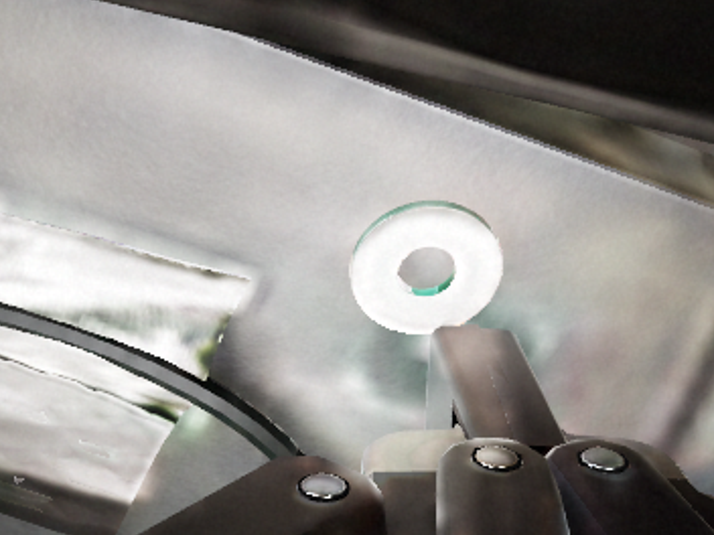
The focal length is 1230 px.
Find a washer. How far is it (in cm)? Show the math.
Position in the image: (412, 309)
Edges: (351, 286), (500, 245)
Size in pixels = √((500 - 351)² + (286 - 245)²) = 155 px
Actual size ≈ 2.1 cm
Depth = focal length · actual size / size in pixels = 1230 · 2.1 / 155 = 16.7 cm
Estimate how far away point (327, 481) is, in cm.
11.8
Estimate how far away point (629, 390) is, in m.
0.180
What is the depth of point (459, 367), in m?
0.153
